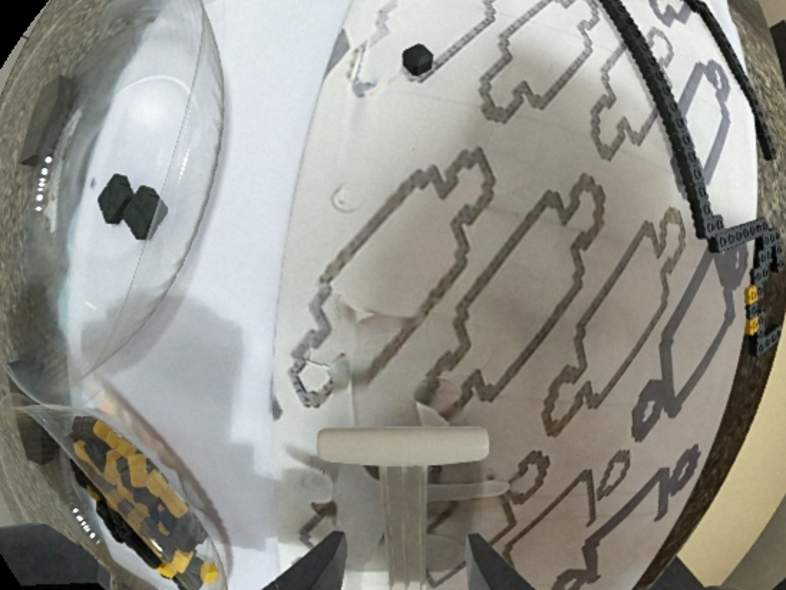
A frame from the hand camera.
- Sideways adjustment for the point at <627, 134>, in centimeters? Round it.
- Right: 8 centimeters.
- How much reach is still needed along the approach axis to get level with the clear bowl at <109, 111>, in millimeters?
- 5 millimeters.
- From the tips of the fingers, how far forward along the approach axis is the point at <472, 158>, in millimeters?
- 11 millimeters.
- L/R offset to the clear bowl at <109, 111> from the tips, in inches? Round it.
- Left: 6 inches.
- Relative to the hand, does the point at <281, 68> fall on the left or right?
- Left.
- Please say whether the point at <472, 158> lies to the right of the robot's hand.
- Yes.
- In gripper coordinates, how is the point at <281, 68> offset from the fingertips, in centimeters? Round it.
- Left: 5 centimeters; up: 17 centimeters; forward: 1 centimeter.
